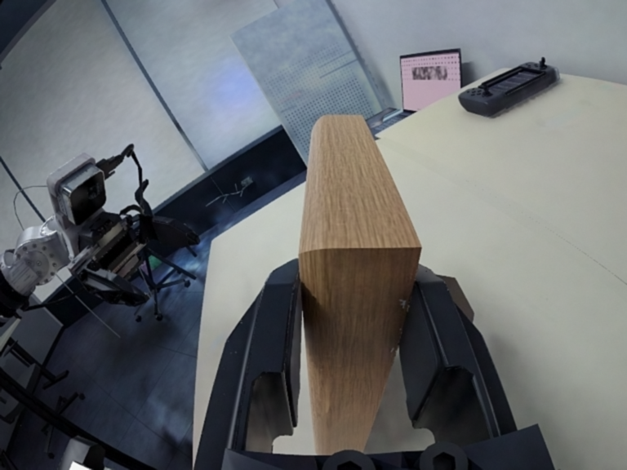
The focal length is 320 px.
hey which is further back, the dark handheld controller seen at (496, 93) or the spot at pixel (580, 467)

The dark handheld controller seen at (496, 93).

Distance of the spot at pixel (322, 4) from the lens?

133.2 centimetres.

Identify the one closer to the camera: the spot at pixel (251, 295) or the spot at pixel (264, 82).

The spot at pixel (251, 295).

